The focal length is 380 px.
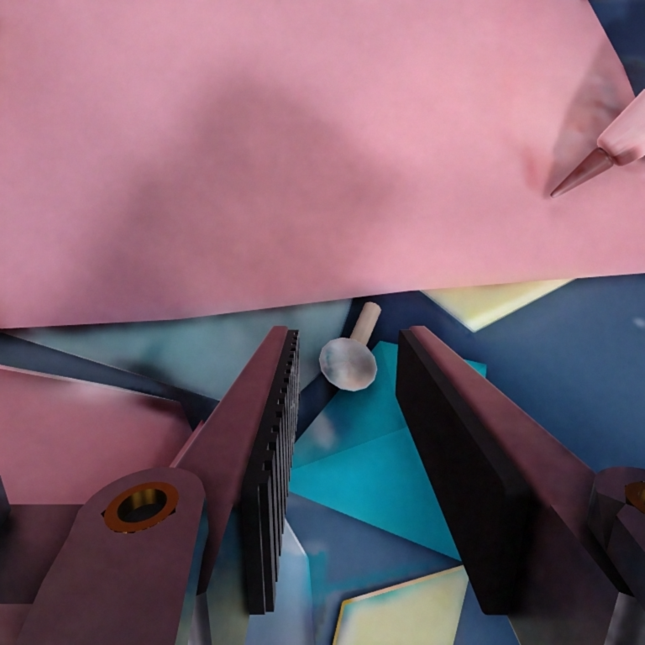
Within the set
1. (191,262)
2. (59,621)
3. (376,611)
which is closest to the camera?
(59,621)

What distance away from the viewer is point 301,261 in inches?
5.14

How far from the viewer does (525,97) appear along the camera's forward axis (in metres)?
0.148

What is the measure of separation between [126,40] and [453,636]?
0.770ft

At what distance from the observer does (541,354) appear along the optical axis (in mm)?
126

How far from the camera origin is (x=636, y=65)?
0.154 m

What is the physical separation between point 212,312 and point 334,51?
116 mm

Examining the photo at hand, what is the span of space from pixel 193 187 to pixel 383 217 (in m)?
0.069

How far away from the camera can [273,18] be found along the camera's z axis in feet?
0.502

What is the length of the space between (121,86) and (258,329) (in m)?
0.110

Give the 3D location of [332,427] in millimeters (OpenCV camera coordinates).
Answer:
(3, 33, 118)

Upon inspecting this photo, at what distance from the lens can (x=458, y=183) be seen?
139 mm

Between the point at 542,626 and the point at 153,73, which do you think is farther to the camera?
the point at 153,73

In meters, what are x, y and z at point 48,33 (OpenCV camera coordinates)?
(-0.108, -0.114, 0.149)

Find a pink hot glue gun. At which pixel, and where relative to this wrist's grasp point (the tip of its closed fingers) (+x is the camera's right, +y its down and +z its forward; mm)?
[620, 137], offset (84, -69, 11)

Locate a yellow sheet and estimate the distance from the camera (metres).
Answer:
[478, 313], 0.129 metres

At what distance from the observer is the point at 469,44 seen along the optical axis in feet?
0.505

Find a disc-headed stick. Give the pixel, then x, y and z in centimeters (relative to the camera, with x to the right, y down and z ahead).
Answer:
(349,359), at (0.8, 1.1, 11.1)

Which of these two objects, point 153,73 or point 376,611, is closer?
point 376,611

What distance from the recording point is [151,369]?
0.125m
